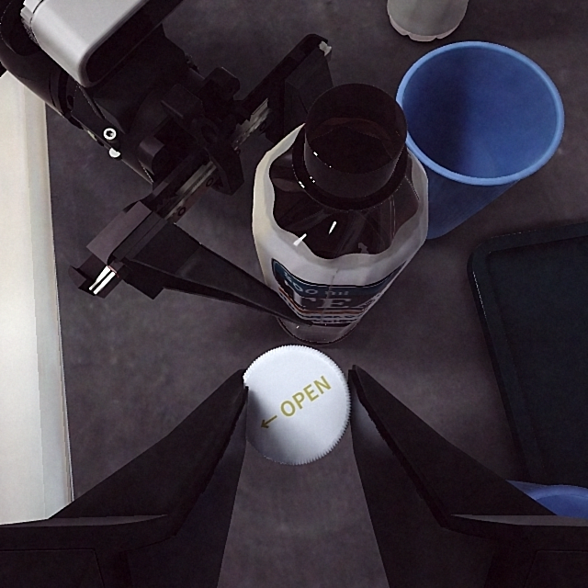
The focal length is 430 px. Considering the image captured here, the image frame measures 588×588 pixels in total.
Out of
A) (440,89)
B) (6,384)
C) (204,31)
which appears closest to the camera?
(440,89)

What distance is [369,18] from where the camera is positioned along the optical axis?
364 mm

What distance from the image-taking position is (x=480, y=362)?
29.3 cm

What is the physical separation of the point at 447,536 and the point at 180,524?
0.125 feet

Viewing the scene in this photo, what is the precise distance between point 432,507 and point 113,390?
0.270 m

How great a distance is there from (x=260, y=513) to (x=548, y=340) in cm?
22.2

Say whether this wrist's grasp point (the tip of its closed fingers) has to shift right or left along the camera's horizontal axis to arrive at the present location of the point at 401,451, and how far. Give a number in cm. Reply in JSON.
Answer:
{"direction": "right", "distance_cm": 2.0}

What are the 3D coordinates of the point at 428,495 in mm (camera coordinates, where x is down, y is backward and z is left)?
(32, -69, -22)

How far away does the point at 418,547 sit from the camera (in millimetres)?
71

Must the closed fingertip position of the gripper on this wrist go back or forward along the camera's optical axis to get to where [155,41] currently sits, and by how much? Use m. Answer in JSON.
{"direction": "forward", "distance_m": 0.067}

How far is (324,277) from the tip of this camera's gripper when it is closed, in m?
0.035

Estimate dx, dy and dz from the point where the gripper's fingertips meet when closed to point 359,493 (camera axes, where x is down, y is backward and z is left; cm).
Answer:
(10.1, -15.4, -4.2)

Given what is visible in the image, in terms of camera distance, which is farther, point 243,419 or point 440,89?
point 440,89

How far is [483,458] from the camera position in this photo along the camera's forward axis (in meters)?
0.278

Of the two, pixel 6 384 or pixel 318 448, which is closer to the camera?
pixel 318 448

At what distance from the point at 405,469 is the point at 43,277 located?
1.022 ft

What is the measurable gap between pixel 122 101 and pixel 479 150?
21.8 cm

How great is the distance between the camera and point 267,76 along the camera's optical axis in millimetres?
217

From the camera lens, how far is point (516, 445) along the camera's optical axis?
0.905 ft

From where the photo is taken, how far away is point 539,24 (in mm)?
360

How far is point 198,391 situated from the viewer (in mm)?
291

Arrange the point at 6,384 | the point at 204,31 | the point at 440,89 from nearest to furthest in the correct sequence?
the point at 440,89 < the point at 6,384 < the point at 204,31

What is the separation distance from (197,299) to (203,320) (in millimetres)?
16

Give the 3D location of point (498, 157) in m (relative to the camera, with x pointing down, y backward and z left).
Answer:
(-0.085, -0.268, -0.127)

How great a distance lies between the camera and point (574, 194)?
12.68 inches

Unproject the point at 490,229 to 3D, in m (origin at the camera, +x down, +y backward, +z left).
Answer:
(-0.048, -0.316, -0.144)
